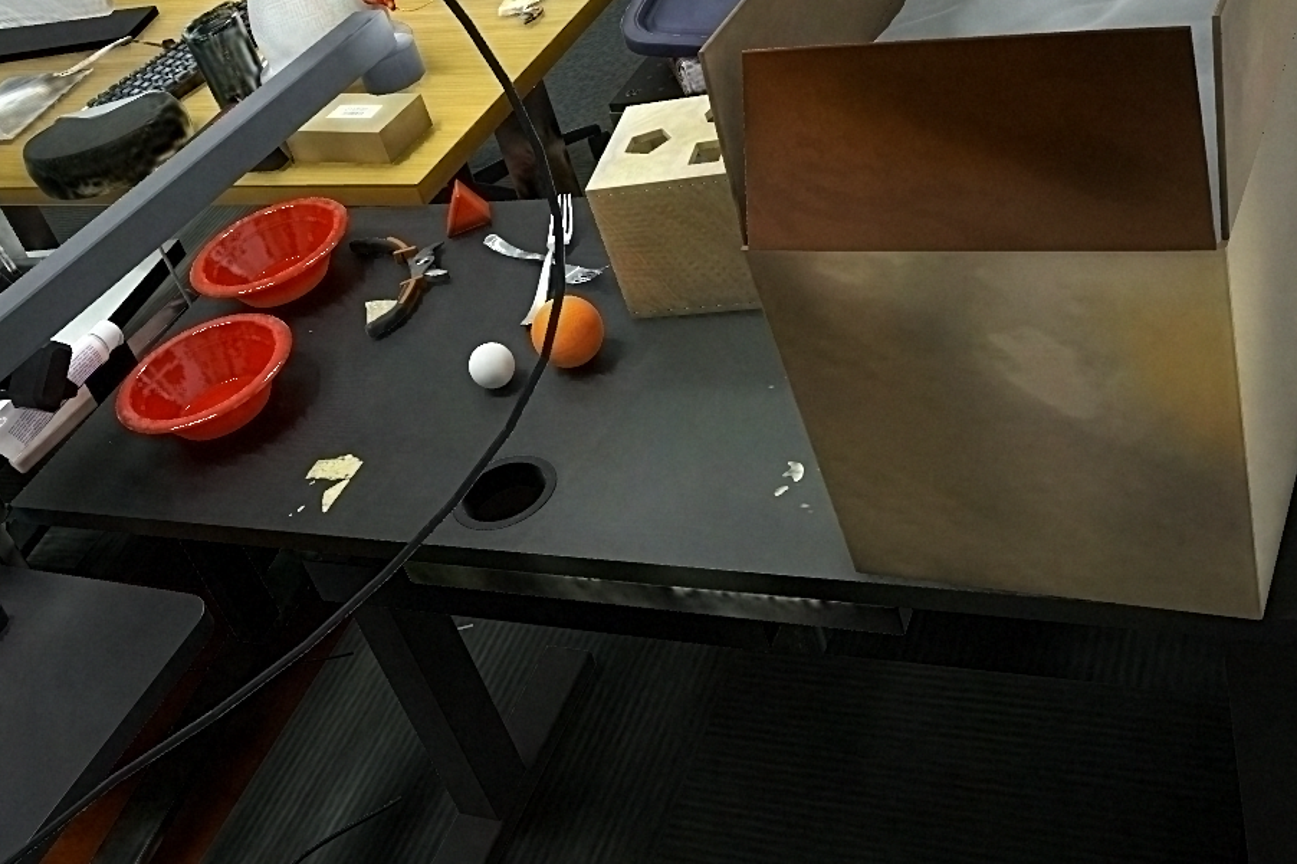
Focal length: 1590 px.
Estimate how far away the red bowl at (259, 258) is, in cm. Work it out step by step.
Real size: about 17.0 cm
Edge pixels: (200, 293), (349, 218)
Size in pixels = sqrt((349 - 200)^2 + (293 - 218)^2) = 167 px
Depth = focal length * real size / size in pixels = 1590 * 17.0 / 167 = 161.9 cm
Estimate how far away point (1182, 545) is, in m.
0.93
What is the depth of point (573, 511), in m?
1.22
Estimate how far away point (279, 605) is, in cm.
237.7
